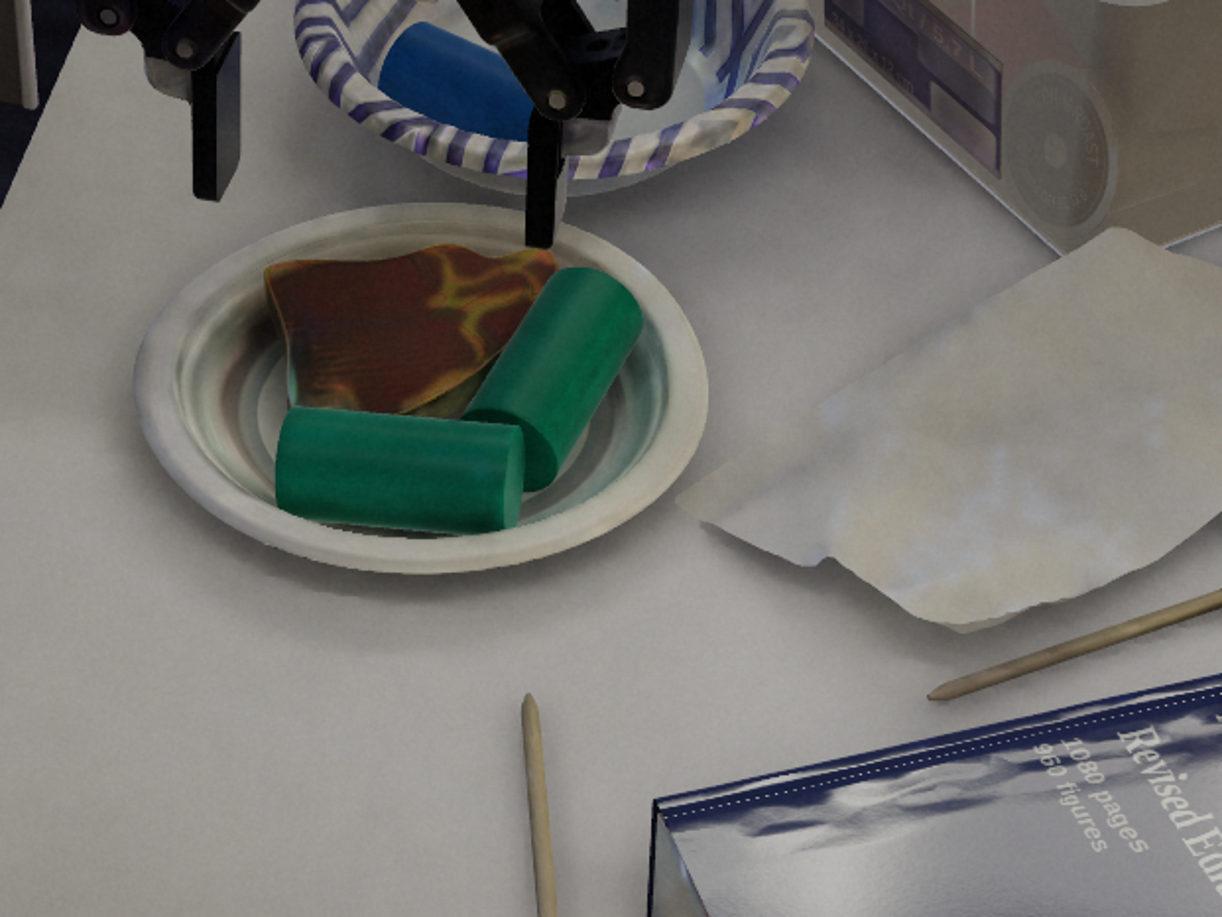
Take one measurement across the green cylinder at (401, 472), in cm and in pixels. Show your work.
Real size ≈ 6.4 cm
Edge pixels: (275, 461), (523, 483)
Size in pixels = sqrt((523 - 275)^2 + (483 - 461)^2) = 249 px
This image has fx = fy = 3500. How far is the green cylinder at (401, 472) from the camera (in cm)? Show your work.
Depth = focal length * real size / size in pixels = 3500 * 6.4 / 249 = 90.0 cm
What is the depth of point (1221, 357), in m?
0.959
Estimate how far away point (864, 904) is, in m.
0.761
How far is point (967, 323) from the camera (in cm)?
95.4
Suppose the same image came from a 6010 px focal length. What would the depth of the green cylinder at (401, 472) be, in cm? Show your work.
Depth = focal length * real size / size in pixels = 6010 * 6.4 / 249 = 154.5 cm
